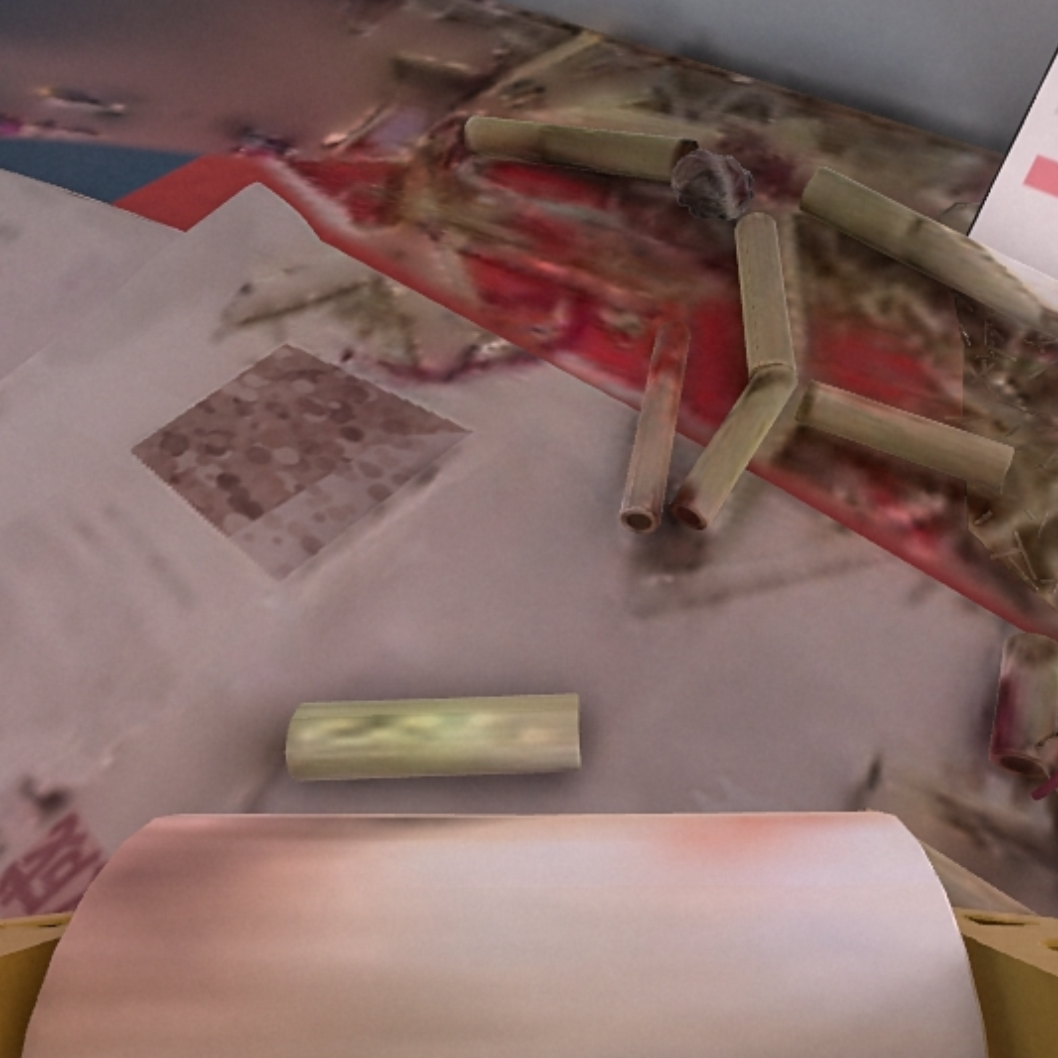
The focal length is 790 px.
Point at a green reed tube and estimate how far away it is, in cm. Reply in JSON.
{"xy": [445, 747], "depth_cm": 18.2}
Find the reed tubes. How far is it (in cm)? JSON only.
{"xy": [1037, 687], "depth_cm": 19.0}
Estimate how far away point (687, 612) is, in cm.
21.8
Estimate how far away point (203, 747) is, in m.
0.20
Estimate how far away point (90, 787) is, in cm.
19.4
